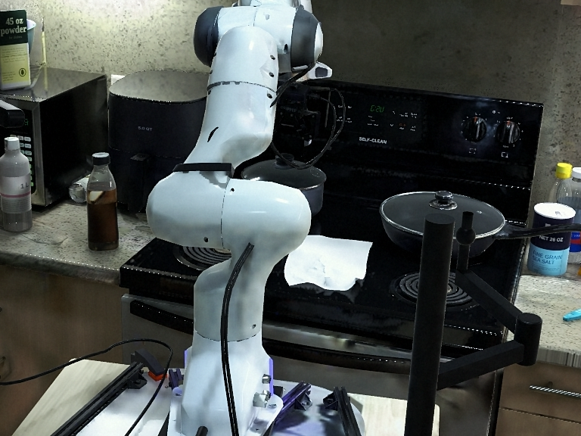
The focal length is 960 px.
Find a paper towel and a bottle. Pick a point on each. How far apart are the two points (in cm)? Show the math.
Paper towel: at (316, 256), depth ≈ 200.1 cm
Bottle: at (100, 177), depth ≈ 208.6 cm
Offset across the image ≈ 49.3 cm
Depth offset = 208.6 − 200.1 = 8.5 cm
Total distance = √(offset across the image² + depth offset²) = √(49.3² + 8.5²) = 50.0 cm
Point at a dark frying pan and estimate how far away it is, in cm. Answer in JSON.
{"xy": [479, 244], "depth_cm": 198.9}
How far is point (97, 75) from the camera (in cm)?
249.6
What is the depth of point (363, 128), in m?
2.270
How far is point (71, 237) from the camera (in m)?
2.207
